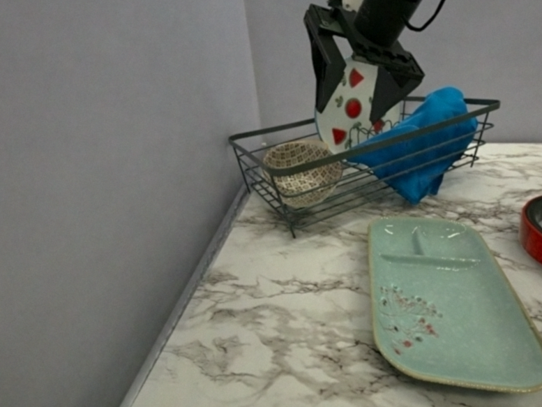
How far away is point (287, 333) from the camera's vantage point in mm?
281

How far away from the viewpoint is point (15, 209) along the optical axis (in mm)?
203

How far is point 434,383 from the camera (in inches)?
8.78

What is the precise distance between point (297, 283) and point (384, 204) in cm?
21.8

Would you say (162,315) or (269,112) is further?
(269,112)

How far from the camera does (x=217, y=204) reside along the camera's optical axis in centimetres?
49.6

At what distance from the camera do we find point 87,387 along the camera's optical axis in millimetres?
252

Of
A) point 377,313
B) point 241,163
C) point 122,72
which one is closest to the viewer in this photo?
point 377,313

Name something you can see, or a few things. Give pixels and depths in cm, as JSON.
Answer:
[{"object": "dark wire dish rack", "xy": [283, 172], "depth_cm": 32.7}, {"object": "light green divided plate", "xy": [422, 277], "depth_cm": 30.6}]

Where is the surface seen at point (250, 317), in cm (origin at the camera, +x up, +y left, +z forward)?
(-11.8, 1.9, 30.3)

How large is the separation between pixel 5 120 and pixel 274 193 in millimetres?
273

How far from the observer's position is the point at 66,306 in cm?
23.6

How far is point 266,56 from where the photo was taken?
66.4cm

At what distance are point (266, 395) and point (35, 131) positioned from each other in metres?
0.26

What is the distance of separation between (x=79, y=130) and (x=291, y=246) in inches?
10.18

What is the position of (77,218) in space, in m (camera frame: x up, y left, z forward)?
(-0.012, 0.150, 0.246)

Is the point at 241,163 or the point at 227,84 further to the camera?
the point at 241,163

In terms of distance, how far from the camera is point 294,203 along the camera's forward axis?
401mm
